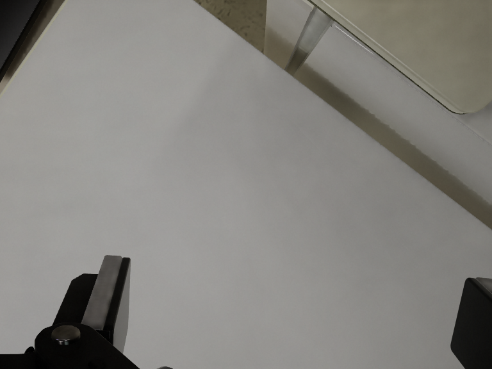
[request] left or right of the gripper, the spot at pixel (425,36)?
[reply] right
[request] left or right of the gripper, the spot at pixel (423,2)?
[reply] right
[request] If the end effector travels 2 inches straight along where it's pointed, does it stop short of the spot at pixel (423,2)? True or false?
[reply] true
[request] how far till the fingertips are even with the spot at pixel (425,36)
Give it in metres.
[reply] 0.098
